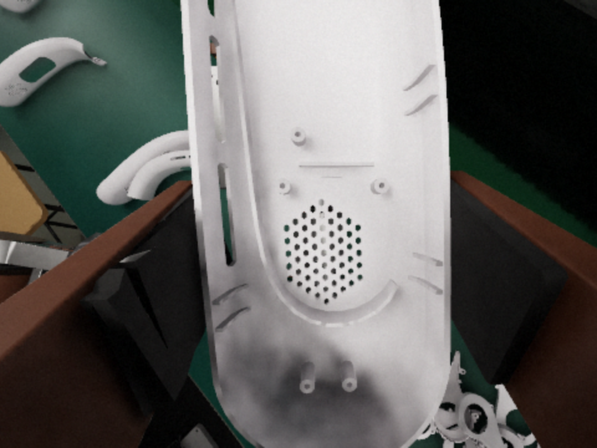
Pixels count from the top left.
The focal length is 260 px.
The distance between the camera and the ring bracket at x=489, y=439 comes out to 27 cm.
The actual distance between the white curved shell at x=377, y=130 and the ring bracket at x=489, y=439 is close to 39 cm.
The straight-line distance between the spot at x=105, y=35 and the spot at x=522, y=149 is 76 cm.
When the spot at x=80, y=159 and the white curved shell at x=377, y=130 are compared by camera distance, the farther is the spot at x=80, y=159.
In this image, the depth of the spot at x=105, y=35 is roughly 55 cm.
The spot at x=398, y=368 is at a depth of 7 cm.
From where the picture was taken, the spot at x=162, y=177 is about 44 cm away.
